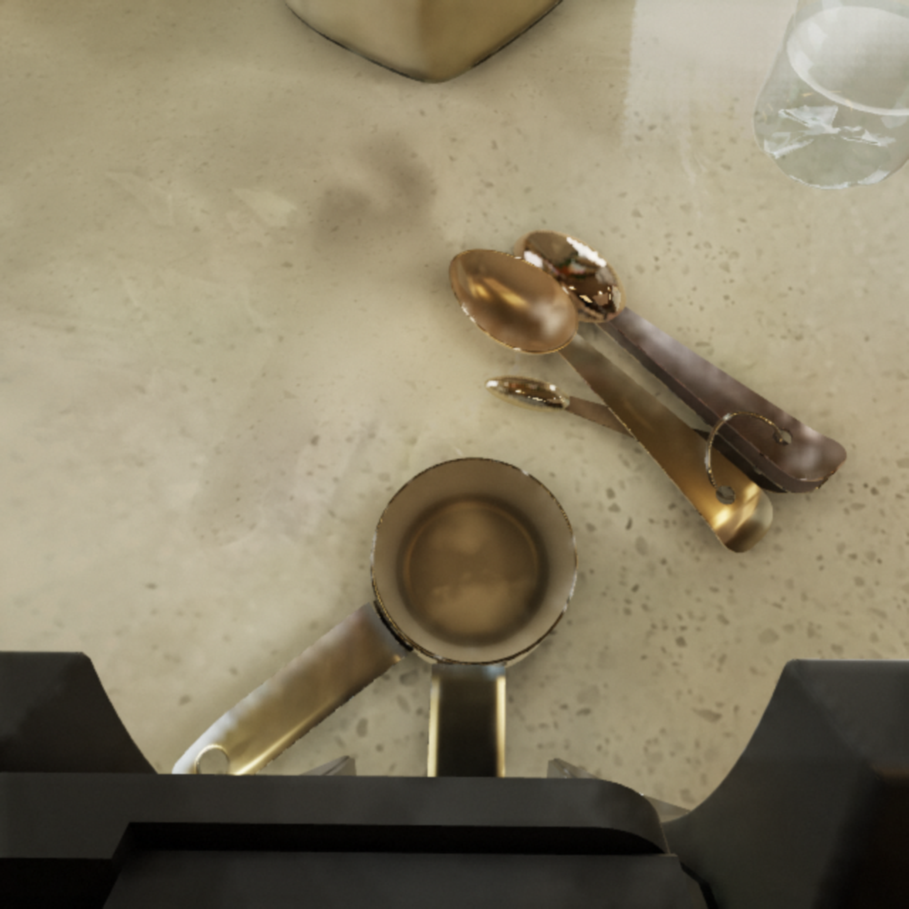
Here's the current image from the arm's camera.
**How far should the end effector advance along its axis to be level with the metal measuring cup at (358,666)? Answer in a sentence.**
Only counting the approach direction, the metal measuring cup at (358,666) is forward of the fingertip plane by 2.5 centimetres.

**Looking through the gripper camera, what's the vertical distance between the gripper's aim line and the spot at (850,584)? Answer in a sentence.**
From the hand camera's perspective, the spot at (850,584) is offset from the gripper centerline by 0.7 centimetres up.

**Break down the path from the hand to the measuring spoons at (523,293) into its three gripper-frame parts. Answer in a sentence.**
Using the gripper's own axes, the move from the fingertips to the measuring spoons at (523,293) is 2.4 centimetres to the right, 8.2 centimetres up and 13.8 centimetres forward.

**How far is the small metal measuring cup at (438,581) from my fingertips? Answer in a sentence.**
The gap from the gripper tips to the small metal measuring cup at (438,581) is around 6.1 centimetres.

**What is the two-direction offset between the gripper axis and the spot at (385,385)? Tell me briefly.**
Shift 2.5 centimetres to the left and 5.4 centimetres up.

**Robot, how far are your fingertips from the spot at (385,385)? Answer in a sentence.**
From the fingertips, the distance to the spot at (385,385) comes to 13.1 centimetres.

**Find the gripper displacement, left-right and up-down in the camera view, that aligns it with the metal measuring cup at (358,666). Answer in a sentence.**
The alignment correction needed for the metal measuring cup at (358,666) in the gripper frame is 2.4 centimetres to the left and 0.9 centimetres up.

